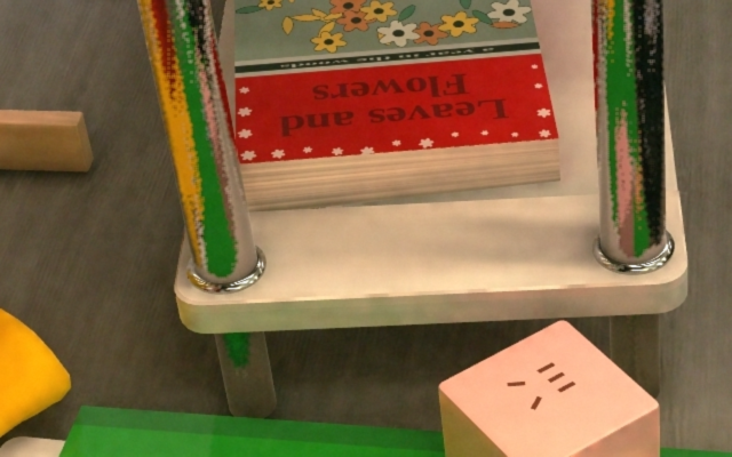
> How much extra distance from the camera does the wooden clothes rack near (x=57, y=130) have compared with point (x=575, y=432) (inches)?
9.9 in.
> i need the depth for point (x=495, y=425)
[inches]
28.2 in.
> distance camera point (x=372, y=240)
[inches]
31.3 in.
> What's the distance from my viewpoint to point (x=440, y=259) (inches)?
30.8 in.
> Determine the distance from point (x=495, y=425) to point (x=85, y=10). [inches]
18.2 in.
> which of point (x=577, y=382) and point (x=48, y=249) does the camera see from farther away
Point (x=48, y=249).
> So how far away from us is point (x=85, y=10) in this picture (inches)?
42.8 in.
